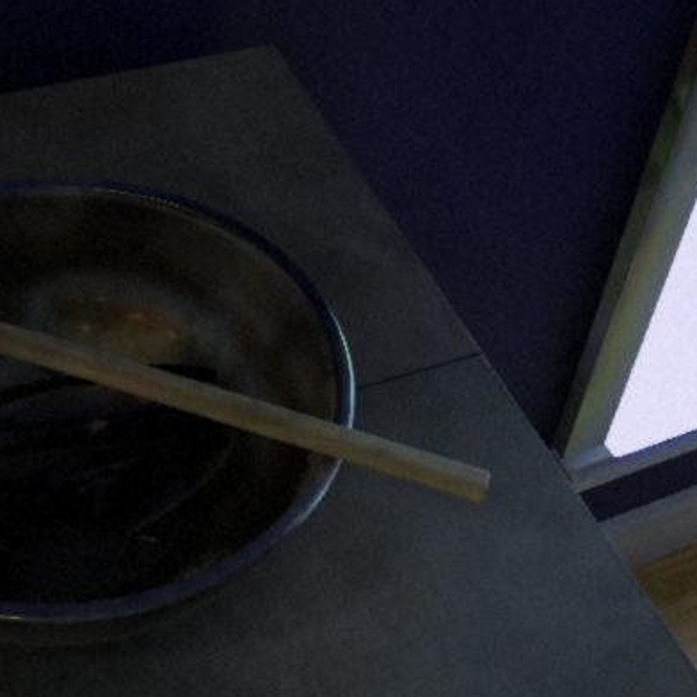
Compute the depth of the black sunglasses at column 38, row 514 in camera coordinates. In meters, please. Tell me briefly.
That's 0.554 metres.
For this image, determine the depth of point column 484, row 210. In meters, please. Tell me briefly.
1.038 metres, roughly.
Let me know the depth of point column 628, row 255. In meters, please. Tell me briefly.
It's 1.135 metres away.
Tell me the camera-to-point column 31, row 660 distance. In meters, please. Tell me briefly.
Depth: 0.550 metres.
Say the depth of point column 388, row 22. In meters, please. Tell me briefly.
0.875 metres, roughly.
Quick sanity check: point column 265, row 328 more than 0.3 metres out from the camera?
yep
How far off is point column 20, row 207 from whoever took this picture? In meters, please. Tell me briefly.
Maybe 0.602 metres.
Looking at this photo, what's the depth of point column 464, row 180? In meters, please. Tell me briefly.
It's 1.005 metres away.
